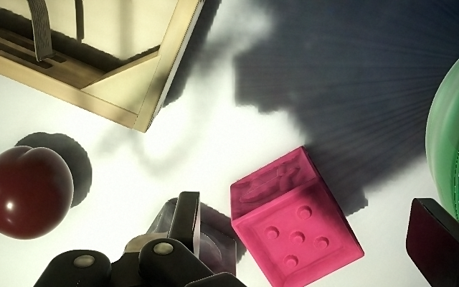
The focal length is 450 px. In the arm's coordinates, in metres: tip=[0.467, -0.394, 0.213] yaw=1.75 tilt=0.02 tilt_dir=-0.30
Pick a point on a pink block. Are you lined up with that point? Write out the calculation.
Pink block: pixel (287, 220)
Where the gripper would land: (274, 128)
Error right in the image: about 0.005 m
Error up in the image: about -0.036 m
Image right, in the arm's axes = (cos(yaw), sin(yaw)) = (cos(1.75), sin(1.75)) = (-0.178, 0.984)
Image up, in the arm's axes = (-sin(yaw), cos(yaw)) = (-0.984, -0.178)
Move = error right * image right + error up * image up = 0.005 * (-0.178, 0.984) + (-0.036) * (-0.984, -0.178) = (0.035, 0.011) m
New position = tip + move = (0.467, -0.394) + (0.035, 0.011) = (0.502, -0.383) m
Distance to move = sqrt(0.035^2 + 0.011^2) = 0.037 m
Lined up (within 0.02 m)? 0.037 >= 0.02, so no
